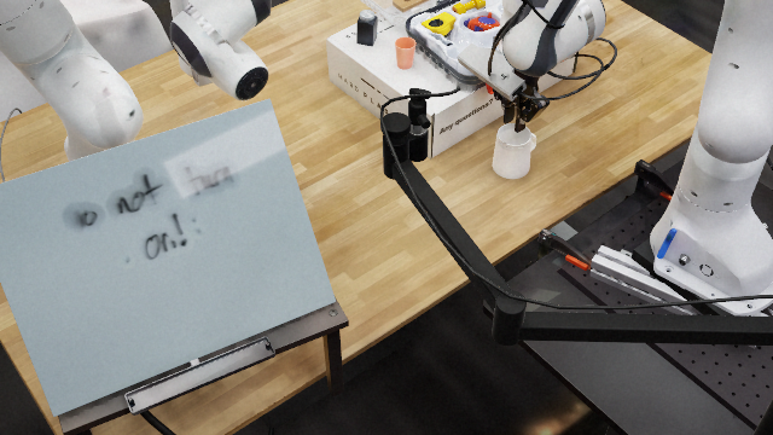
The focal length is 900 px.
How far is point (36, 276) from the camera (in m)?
1.13
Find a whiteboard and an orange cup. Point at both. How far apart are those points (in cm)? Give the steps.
Whiteboard: at (179, 213), depth ≈ 119.1 cm
Orange cup: at (405, 46), depth ≈ 178.3 cm
Gap across the image ≈ 45.4 cm
Depth gap = 178.3 − 119.1 = 59.2 cm
Straight-line distance = √(gap across the image² + depth gap²) = √(45.4² + 59.2²) = 74.6 cm
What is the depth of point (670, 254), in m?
1.46
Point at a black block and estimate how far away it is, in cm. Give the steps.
Position in the image: (365, 35)
Opposite edges: (367, 9), (367, 45)
Apparent span = 45 − 9 = 36 px
Actual span ≈ 7.3 cm
Distance from the camera = focal length × actual span / apparent span = 900 × 7.3 / 36 = 182.5 cm
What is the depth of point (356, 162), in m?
1.77
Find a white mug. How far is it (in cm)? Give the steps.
Position in the image: (511, 149)
Opposite edges: (495, 146), (530, 156)
Apparent span = √((530 − 495)² + (156 − 146)²) = 36 px
Actual span ≈ 6.8 cm
Distance from the camera = focal length × actual span / apparent span = 900 × 6.8 / 36 = 170.0 cm
